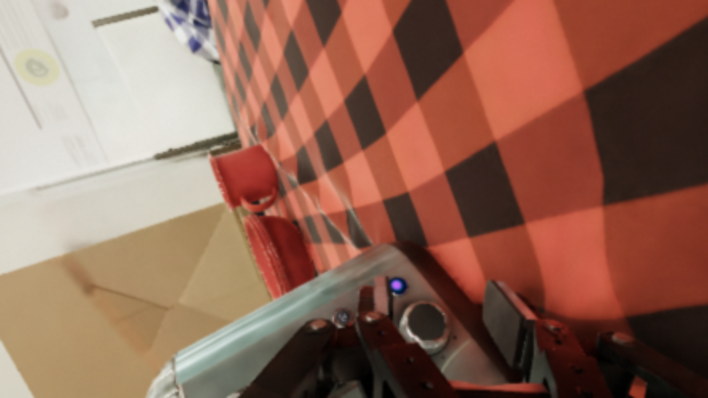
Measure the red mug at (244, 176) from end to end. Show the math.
True span ≈ 9.7 cm
Edge pixels: (238, 150), (254, 212)
Apparent span = √((254 − 238)² + (212 − 150)²) = 64 px
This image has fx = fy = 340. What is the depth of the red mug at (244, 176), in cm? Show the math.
Depth = focal length × true span ÷ apparent span = 340 × 9.7 ÷ 64 = 51.5 cm
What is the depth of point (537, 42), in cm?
12.3
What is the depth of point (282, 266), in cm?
46.7
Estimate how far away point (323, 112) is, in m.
0.30
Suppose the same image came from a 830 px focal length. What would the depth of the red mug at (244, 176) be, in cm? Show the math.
Depth = focal length × true span ÷ apparent span = 830 × 9.7 ÷ 64 = 125.8 cm
